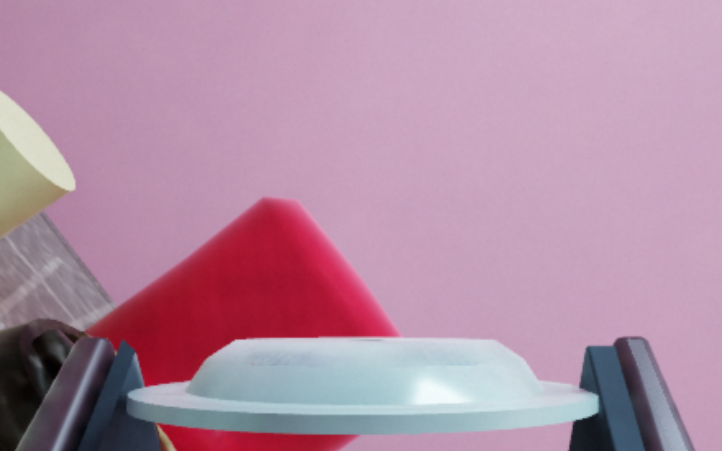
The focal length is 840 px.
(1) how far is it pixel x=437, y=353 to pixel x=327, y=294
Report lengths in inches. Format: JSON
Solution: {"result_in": 15}
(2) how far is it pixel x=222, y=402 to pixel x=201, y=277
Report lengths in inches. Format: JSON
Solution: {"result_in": 16}
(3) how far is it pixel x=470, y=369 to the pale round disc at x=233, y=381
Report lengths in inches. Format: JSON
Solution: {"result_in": 1}
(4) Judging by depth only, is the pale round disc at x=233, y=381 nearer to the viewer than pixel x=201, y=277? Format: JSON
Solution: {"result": true}
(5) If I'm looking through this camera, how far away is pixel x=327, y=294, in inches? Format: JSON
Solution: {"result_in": 18}
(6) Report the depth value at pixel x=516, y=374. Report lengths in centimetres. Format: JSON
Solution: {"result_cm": 8}
